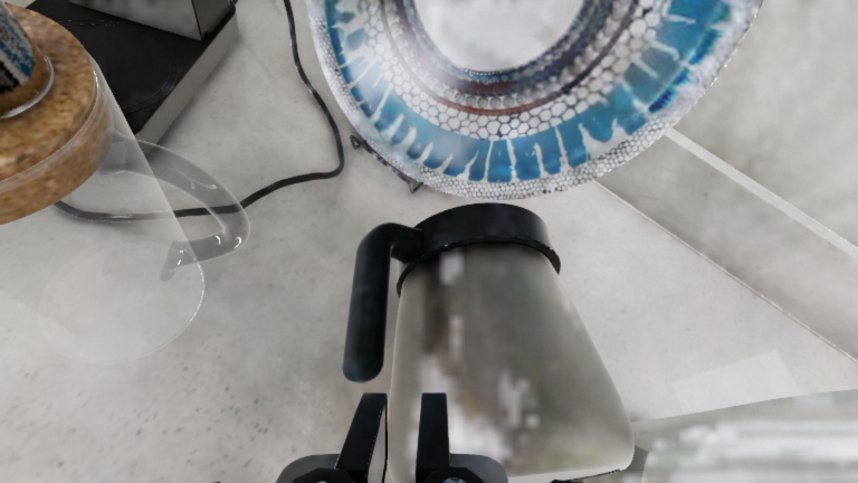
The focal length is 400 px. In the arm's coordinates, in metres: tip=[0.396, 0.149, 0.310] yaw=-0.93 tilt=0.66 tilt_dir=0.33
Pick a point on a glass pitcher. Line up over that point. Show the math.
Glass pitcher: at (85, 294)
Spot straight below the gripper: (351, 465)
Offset right in the image ≈ -0.157 m
Offset up in the image ≈ 0.074 m
Image right, in the arm's axes = (cos(yaw), sin(yaw)) = (cos(-0.93), sin(-0.93)) = (0.598, -0.802)
Image up, in the arm's axes = (-sin(yaw), cos(yaw)) = (0.802, 0.598)
Move = offset right × image right + offset up × image up = -0.157 × (0.598, -0.802) + 0.074 × (0.802, 0.598) = (-0.035, 0.170) m
Goal = tip + move = (0.396, 0.149) + (-0.035, 0.170) = (0.361, 0.319) m
Length of the move = √((-0.035)² + 0.170²) = 0.174 m
Already lined up (within 0.02 m)? 0.174 ≥ 0.02, so no
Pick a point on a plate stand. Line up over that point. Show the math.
Plate stand: at (390, 168)
Spot straight below the gripper: (351, 465)
Offset right in the image ≈ 0.012 m
Offset up in the image ≈ 0.272 m
Image right, in the arm's axes = (cos(yaw), sin(yaw)) = (cos(-0.93), sin(-0.93)) = (0.598, -0.802)
Image up, in the arm's axes = (-sin(yaw), cos(yaw)) = (0.802, 0.598)
Move = offset right × image right + offset up × image up = 0.012 × (0.598, -0.802) + 0.272 × (0.802, 0.598) = (0.225, 0.153) m
Goal = tip + move = (0.396, 0.149) + (0.225, 0.153) = (0.621, 0.302) m
Length of the move = √(0.225² + 0.153²) = 0.272 m
Already lined up (within 0.02 m)? 0.272 ≥ 0.02, so no
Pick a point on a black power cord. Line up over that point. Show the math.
Black power cord: at (313, 177)
Spot straight below the gripper: (351, 465)
Offset right in the image ≈ -0.062 m
Offset up in the image ≈ 0.233 m
Image right, in the arm's axes = (cos(yaw), sin(yaw)) = (cos(-0.93), sin(-0.93)) = (0.598, -0.802)
Image up, in the arm's axes = (-sin(yaw), cos(yaw)) = (0.802, 0.598)
Move = offset right × image right + offset up × image up = -0.062 × (0.598, -0.802) + 0.233 × (0.802, 0.598) = (0.150, 0.189) m
Goal = tip + move = (0.396, 0.149) + (0.150, 0.189) = (0.546, 0.338) m
Length of the move = √(0.150² + 0.189²) = 0.241 m
Already lined up (within 0.02 m)? 0.241 ≥ 0.02, so no
